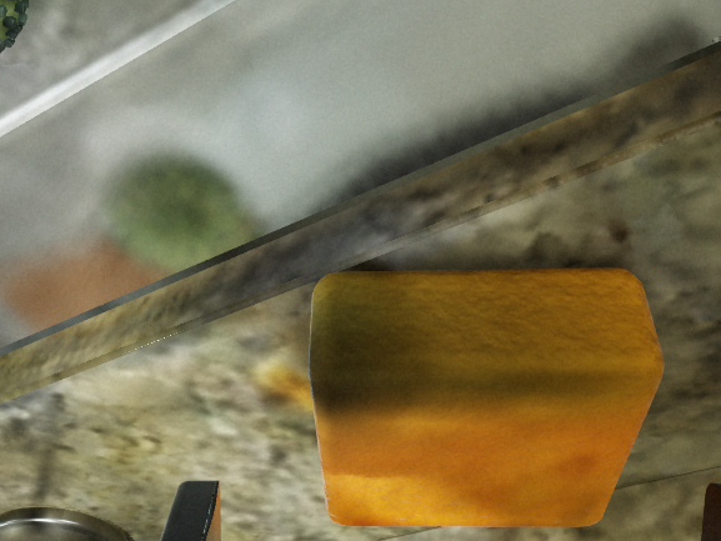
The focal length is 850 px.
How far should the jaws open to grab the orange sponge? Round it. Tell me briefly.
0.07m, roughly.

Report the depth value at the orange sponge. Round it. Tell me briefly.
0.18m.

